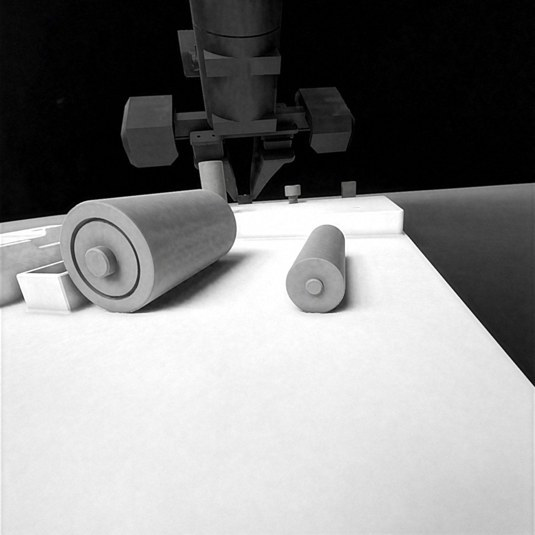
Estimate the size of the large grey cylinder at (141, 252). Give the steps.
Real span ≈ 6.1 cm
Edge pixels: (63, 261), (234, 243)
Span in the image = √((234 − 63)² + (261 − 243)²) = 172 px
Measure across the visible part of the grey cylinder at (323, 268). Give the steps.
Real span ≈ 1.5 cm
Edge pixels: (290, 268), (345, 268)
Span in the image = 345 − 290 = 55 px
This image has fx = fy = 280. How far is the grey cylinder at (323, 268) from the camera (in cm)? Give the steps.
Depth = focal length × real span / span in the image = 280 × 1.5 / 55 = 7.6 cm
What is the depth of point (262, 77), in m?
0.190
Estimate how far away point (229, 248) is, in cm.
12.7
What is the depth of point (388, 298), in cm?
7.8
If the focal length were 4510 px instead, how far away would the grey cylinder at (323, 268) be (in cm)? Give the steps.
Depth = focal length × real span / span in the image = 4510 × 1.5 / 55 = 123.0 cm
